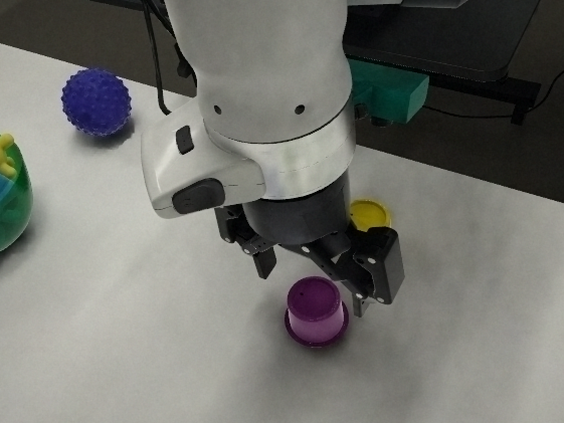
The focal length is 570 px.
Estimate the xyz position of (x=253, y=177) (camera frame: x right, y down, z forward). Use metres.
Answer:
(-0.015, -0.019, 0.310)

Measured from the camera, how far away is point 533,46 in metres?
1.733

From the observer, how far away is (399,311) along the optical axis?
0.528m

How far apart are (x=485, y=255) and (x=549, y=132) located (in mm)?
1094

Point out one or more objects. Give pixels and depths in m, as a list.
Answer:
- purple stacking cup (304,320): 0.485 m
- purple ball (97,115): 0.691 m

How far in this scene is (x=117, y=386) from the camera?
20.21 inches

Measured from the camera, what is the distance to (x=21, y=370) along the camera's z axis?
0.536m

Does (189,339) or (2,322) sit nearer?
(189,339)

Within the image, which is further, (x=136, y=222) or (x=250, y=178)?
(x=136, y=222)

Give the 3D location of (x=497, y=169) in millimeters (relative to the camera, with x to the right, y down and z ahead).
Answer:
(542, -106, 1436)

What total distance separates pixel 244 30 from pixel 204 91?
6.0 cm

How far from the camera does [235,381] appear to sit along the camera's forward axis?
503 mm

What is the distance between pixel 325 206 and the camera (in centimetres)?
35.1

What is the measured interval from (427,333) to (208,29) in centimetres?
36.5

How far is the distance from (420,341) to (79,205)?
0.418m

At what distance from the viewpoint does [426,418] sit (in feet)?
1.520

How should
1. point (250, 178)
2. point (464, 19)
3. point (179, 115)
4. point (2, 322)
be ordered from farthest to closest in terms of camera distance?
point (464, 19) → point (2, 322) → point (179, 115) → point (250, 178)

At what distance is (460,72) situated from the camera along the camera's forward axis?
58.5cm
